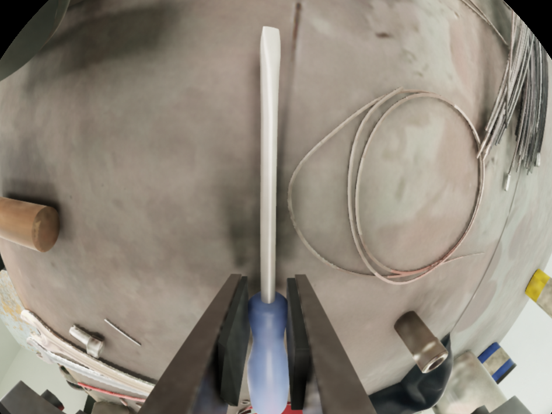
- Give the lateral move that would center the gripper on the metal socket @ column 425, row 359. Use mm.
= 96 to the right
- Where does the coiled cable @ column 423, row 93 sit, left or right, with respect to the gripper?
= right
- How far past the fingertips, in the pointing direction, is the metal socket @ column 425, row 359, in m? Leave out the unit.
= 0.009
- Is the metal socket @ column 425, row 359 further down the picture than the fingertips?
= yes
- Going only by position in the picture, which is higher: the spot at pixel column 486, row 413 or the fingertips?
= the fingertips
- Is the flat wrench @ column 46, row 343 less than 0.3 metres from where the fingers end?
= yes
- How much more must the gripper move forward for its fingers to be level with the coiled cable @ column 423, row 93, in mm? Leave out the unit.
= 8
